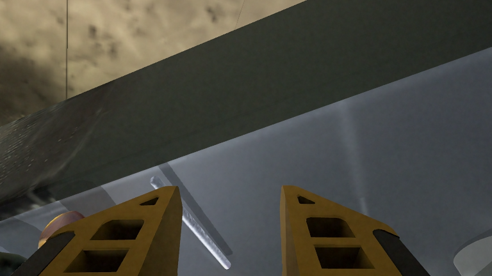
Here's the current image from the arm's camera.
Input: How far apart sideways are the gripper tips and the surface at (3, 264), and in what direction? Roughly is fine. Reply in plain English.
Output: Relative to the jaws, the side-to-side position of the surface at (3, 264) is 15 cm left.
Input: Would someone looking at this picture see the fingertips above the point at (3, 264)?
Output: Yes.
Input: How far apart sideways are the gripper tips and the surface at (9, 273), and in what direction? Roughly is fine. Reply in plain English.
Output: Relative to the jaws, the side-to-side position of the surface at (9, 273) is 15 cm left.
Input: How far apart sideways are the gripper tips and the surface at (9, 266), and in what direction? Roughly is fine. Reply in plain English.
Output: Relative to the jaws, the side-to-side position of the surface at (9, 266) is 15 cm left.
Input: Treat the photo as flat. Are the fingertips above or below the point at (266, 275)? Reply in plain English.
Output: The fingertips appear above the point at (266, 275) in the photo.
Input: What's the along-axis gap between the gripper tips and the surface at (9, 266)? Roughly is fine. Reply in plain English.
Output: The forward offset of the surface at (9, 266) from the gripper's fingertips along the approach axis is 3 cm.
